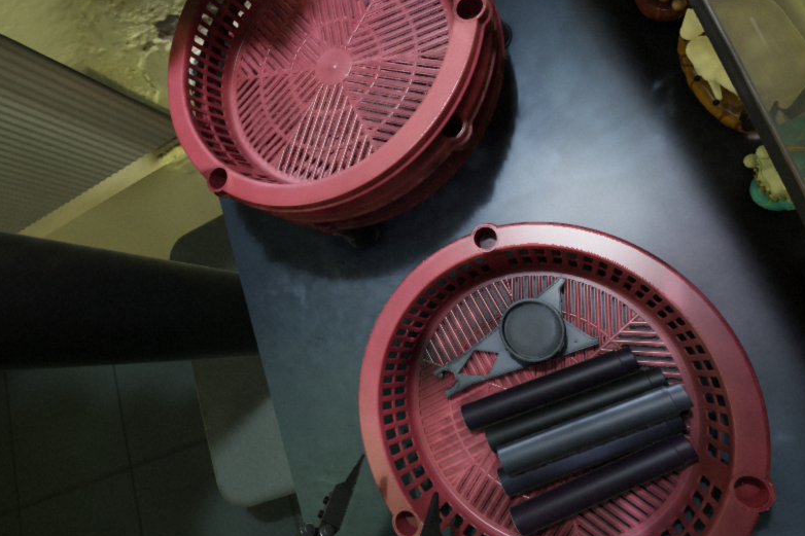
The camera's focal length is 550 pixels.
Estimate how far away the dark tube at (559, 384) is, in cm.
46.8
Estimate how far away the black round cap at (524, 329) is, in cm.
45.8
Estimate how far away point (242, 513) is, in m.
1.299
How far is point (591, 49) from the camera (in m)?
0.548
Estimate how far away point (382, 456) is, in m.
0.491
